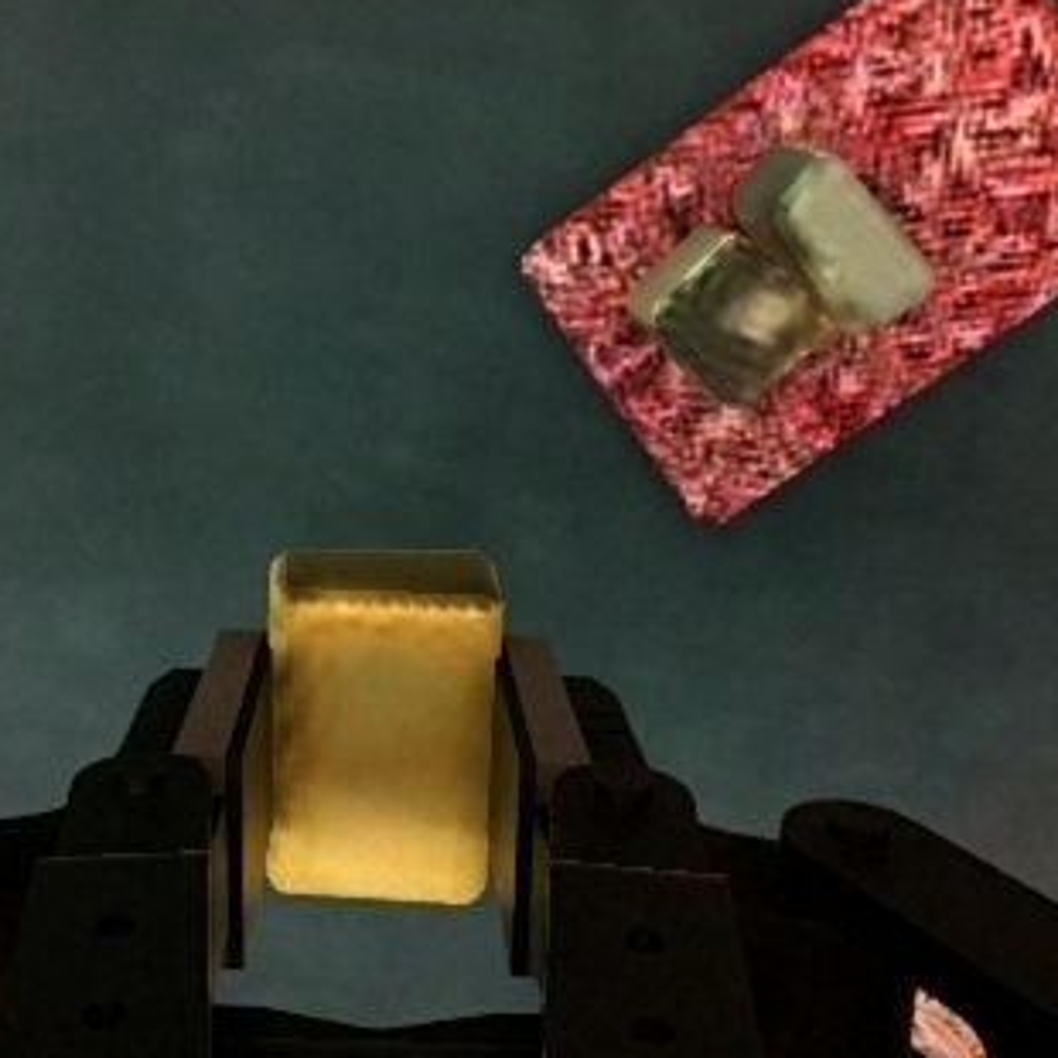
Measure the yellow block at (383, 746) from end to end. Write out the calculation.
Real span ~ 4.0 cm
Endpoints: (382, 896), (386, 549)
Apparent span = sqrt((386 - 382)**2 + (896 - 549)**2) = 347 px
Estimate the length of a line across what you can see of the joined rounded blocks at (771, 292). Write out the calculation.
Real span ~ 3.4 cm
Endpoints: (686, 371), (873, 198)
Apparent span = sqrt((873 - 686)**2 + (371 - 198)**2) = 255 px
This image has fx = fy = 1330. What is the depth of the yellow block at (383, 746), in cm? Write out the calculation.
Depth = focal length * real span / apparent span = 1330 * 4.0 / 347 = 15.3 cm
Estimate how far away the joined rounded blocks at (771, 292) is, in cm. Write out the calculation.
Depth = focal length * real span / apparent span = 1330 * 3.4 / 255 = 17.7 cm
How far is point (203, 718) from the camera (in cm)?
13.0
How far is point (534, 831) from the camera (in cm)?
12.2
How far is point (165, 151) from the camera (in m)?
0.205
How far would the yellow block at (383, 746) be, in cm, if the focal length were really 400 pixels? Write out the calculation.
Depth = focal length * real span / apparent span = 400 * 4.0 / 347 = 4.6 cm
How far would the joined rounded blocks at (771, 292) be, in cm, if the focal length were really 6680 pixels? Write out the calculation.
Depth = focal length * real span / apparent span = 6680 * 3.4 / 255 = 89.1 cm
